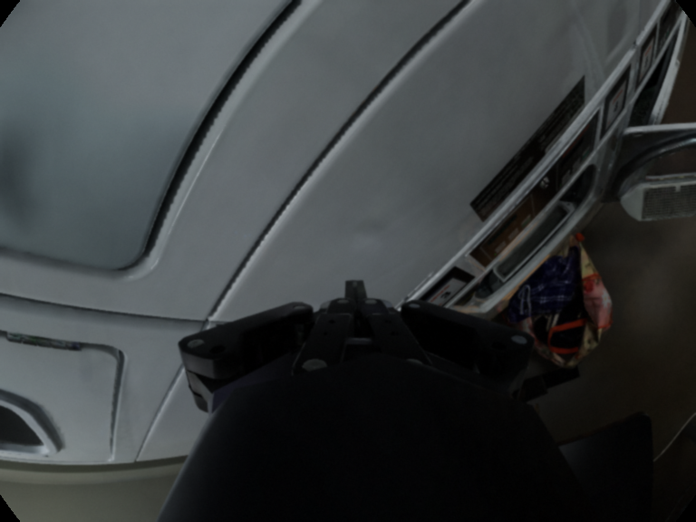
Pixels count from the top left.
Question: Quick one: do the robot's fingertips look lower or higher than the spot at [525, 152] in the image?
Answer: lower

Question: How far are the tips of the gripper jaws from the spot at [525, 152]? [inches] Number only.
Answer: 10.5

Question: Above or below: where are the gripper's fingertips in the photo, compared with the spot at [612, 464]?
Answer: above

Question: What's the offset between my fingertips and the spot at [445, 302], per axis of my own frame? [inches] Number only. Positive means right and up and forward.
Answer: [+7.3, -5.5, +13.4]

